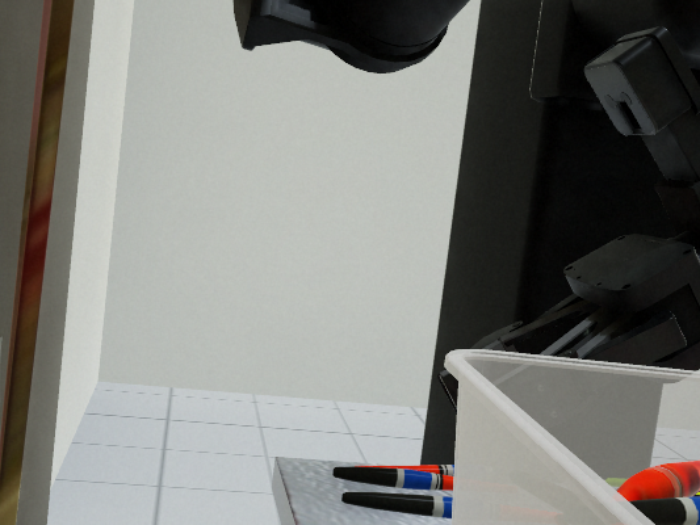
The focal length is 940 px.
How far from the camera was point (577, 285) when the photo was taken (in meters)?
0.498

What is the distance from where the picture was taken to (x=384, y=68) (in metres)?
0.550

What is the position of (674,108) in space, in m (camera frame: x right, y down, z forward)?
(0.157, -0.075, 0.458)

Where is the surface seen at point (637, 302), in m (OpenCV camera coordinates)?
(0.136, 0.019, 0.448)

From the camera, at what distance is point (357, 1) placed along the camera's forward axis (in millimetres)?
504

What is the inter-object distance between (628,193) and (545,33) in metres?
0.152

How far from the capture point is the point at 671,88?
1.498ft

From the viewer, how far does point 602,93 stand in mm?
487

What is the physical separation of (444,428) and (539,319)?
40.7 cm

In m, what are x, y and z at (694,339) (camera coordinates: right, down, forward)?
(0.166, 0.037, 0.457)

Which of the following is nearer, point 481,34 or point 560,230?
point 560,230

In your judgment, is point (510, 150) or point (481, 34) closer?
point (510, 150)

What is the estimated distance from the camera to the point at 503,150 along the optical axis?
0.822 metres

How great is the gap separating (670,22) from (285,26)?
250mm

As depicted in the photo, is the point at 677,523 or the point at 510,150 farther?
the point at 510,150

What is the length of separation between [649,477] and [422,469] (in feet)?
0.589

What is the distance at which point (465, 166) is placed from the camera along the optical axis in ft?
2.942

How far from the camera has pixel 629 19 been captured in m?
0.629

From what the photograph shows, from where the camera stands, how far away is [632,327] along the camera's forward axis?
0.461 m

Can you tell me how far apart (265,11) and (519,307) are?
0.364 metres

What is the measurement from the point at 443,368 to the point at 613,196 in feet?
0.790

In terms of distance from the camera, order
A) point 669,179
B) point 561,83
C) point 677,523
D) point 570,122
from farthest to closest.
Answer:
point 570,122, point 561,83, point 669,179, point 677,523

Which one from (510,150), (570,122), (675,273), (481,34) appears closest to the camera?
(675,273)
